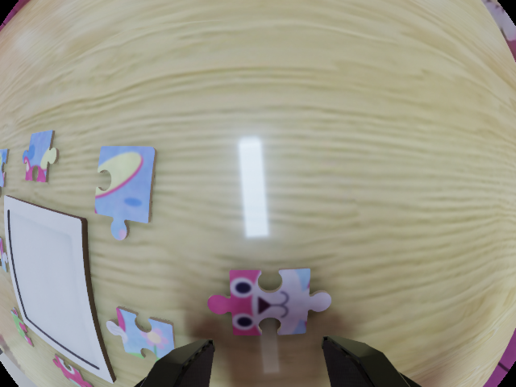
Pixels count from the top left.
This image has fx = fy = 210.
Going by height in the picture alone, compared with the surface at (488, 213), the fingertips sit lower.
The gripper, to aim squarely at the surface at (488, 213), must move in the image up.
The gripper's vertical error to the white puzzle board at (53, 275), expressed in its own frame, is 0.3in up.
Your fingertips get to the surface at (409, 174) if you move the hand 2.5in right, 2.5in up and 0.4in forward.
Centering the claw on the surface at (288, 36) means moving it 0.4in right and 5.0in up.
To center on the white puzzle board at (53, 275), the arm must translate left.
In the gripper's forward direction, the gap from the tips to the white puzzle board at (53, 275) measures 0.4in.
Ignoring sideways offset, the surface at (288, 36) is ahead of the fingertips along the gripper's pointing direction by 0.4in.
